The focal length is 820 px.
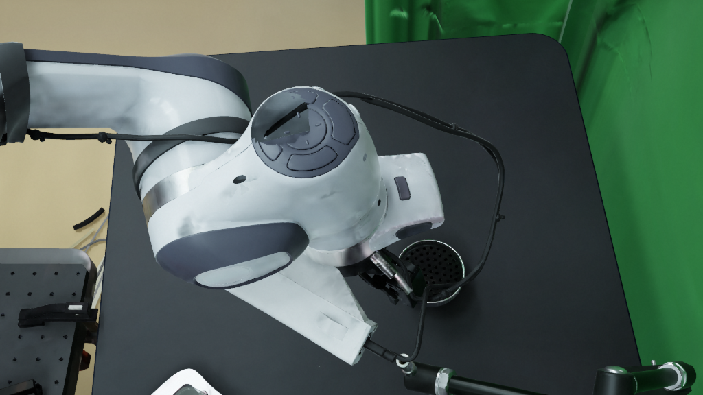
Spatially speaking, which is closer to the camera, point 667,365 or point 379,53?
point 667,365

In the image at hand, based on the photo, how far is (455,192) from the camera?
115.7cm

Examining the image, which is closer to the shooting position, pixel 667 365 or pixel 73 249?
pixel 667 365

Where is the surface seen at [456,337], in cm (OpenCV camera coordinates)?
(13.4, 18.0, 105.3)

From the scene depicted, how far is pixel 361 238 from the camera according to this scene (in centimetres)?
64.2

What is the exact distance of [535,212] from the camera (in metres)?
1.137

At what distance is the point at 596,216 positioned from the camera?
44.52 inches

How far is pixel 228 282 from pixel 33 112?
0.180m

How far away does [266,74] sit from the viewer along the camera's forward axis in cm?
126.9

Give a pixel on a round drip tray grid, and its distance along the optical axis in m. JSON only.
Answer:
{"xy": [426, 278], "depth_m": 1.058}

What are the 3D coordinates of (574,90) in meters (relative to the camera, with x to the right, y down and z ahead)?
(0.335, -0.161, 1.234)

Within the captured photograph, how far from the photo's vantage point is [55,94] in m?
0.542

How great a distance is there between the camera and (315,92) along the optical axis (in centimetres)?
55.7

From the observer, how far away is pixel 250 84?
1260mm

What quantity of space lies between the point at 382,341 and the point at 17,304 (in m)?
0.486

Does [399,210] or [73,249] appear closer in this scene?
[399,210]

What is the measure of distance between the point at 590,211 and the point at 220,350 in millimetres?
535

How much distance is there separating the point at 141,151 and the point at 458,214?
0.625 meters
